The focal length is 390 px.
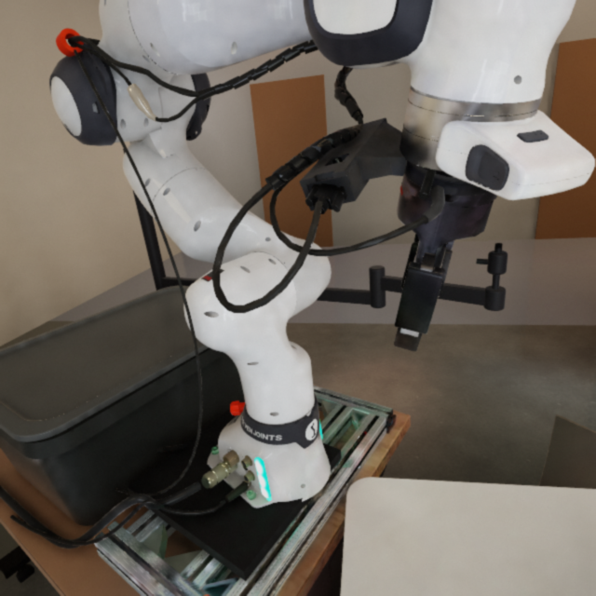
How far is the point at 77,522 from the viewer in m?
0.668

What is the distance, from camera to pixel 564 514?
22.97 inches

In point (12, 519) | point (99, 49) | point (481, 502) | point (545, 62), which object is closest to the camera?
point (545, 62)

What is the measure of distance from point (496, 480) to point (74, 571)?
149.3 cm

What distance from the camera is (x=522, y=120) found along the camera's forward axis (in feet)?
0.829

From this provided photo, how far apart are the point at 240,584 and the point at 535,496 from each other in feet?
1.530

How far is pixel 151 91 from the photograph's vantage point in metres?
0.509

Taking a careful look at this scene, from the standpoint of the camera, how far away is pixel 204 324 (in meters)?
0.458

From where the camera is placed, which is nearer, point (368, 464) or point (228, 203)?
point (228, 203)

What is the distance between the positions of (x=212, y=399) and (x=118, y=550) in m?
0.308

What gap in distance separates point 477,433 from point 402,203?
1.780m

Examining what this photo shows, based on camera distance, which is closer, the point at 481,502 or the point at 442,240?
the point at 442,240

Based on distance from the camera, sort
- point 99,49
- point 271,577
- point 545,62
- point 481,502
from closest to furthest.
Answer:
point 545,62 → point 99,49 → point 271,577 → point 481,502

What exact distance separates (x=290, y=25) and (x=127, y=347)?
2.121ft

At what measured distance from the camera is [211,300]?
0.451m

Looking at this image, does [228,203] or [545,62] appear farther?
[228,203]

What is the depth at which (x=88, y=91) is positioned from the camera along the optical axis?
0.463 meters

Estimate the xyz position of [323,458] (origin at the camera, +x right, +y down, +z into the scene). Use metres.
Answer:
(0.042, 0.266, 0.648)

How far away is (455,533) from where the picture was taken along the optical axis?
57.3 centimetres

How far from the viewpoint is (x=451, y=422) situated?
1873mm

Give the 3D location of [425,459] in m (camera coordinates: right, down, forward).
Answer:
(0.542, 0.689, 1.668)

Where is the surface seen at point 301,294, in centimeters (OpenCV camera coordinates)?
(0.5, -0.5, 54.1)

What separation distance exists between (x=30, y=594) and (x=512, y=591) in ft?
4.934
